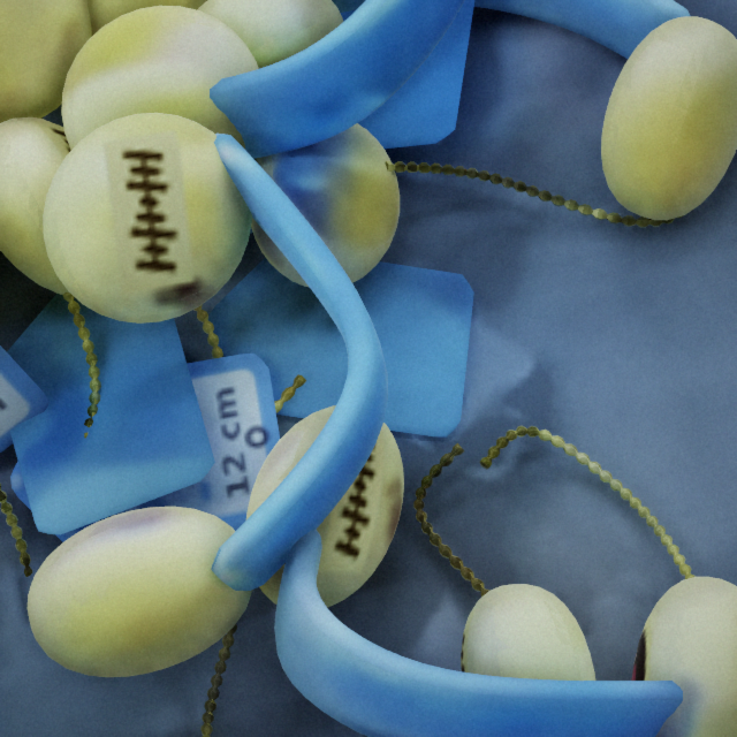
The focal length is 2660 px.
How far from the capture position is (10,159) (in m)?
0.594

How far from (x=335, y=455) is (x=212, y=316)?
3.45 inches

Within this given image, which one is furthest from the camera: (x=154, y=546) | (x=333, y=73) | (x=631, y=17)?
(x=631, y=17)

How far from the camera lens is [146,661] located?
0.545 m

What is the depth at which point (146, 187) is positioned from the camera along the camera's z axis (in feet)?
1.852

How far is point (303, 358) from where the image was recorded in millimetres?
608

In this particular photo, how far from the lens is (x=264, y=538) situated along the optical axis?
1.752 feet

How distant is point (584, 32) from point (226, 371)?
0.398 ft

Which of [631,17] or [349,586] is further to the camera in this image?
[631,17]

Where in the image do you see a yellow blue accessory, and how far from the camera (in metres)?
[111,348], 0.603 metres

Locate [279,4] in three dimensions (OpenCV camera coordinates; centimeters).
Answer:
(-2.0, -8.3, 60.9)

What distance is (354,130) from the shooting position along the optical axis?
23.96 inches

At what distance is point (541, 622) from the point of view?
21.24 inches

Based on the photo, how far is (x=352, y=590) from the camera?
0.564m

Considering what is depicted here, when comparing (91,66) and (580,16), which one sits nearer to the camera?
(91,66)

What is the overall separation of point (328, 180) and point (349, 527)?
0.086m

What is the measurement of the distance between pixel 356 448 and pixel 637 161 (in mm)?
100

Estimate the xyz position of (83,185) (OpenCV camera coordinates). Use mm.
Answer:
(-60, -39, 565)
